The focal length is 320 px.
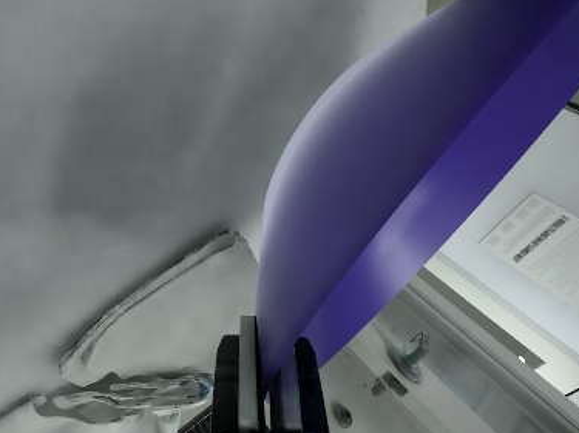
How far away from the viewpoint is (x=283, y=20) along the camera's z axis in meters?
0.162

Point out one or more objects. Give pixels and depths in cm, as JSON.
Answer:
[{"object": "white towel", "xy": [221, 271], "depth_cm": 24.7}]

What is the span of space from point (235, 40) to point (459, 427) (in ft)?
3.171

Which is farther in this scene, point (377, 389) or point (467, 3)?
point (377, 389)

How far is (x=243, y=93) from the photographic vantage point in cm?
17.4

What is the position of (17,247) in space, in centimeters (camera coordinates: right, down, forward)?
(-12.6, 1.4, 12.8)

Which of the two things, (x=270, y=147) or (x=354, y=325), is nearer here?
(x=354, y=325)

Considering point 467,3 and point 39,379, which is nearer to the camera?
point 467,3

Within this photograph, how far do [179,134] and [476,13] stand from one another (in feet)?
0.431

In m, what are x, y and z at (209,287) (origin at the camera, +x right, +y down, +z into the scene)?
(-0.068, 0.058, 0.250)

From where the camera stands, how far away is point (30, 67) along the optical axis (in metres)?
0.092

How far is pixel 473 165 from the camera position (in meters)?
0.211

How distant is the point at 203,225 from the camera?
0.758ft

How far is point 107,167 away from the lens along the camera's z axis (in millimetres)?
137

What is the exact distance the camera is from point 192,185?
0.629ft

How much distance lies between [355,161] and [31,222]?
0.143 meters

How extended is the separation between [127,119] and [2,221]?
2.66 inches

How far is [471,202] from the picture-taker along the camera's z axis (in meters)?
0.225
